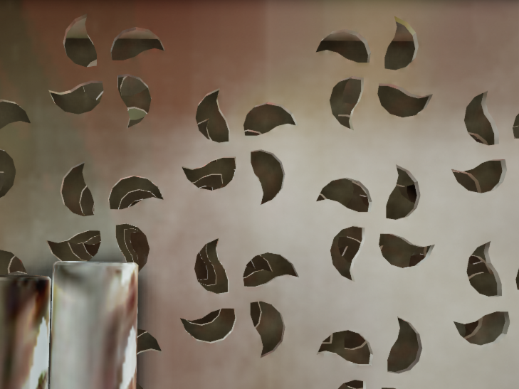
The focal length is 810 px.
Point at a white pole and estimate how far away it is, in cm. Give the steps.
Pixel: (81, 329)
Edge pixels: (50, 362), (136, 363)
Span in the image = √((136 − 50)² + (363 − 362)²) = 86 px
Physical span ≈ 1.5 cm
Depth = focal length × physical span ÷ span in the image = 810 × 1.5 ÷ 86 = 14.1 cm
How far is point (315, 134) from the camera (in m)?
0.153
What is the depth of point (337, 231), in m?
0.151
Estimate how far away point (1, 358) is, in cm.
13.5
